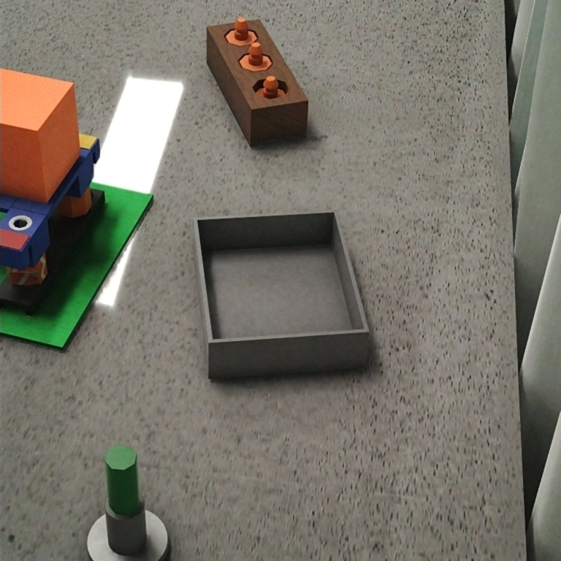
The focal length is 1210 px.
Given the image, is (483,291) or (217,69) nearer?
(483,291)

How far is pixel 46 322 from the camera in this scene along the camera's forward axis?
818mm

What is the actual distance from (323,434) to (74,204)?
0.256 metres

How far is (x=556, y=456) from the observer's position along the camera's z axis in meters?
0.677

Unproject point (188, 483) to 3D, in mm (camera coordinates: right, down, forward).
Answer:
(-56, 122, 730)

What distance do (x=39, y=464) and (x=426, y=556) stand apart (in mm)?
238

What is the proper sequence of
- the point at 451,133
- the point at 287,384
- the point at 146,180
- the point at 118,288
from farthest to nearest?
the point at 451,133, the point at 146,180, the point at 118,288, the point at 287,384

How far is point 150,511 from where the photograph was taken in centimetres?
71.4

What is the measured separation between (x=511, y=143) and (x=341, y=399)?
33.8cm

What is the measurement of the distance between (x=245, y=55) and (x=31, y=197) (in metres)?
0.270

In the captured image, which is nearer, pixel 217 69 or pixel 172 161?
pixel 172 161

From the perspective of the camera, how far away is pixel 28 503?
714 millimetres

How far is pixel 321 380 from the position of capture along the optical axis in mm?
795

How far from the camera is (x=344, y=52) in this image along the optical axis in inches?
42.78

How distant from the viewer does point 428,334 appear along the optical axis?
2.724ft

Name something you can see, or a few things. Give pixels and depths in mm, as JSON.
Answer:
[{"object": "bin", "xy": [256, 297], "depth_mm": 844}, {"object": "green rod", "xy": [121, 495], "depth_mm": 650}]

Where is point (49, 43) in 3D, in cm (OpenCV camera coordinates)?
(-20.6, -21.1, 107.9)

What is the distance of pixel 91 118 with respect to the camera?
0.999 metres
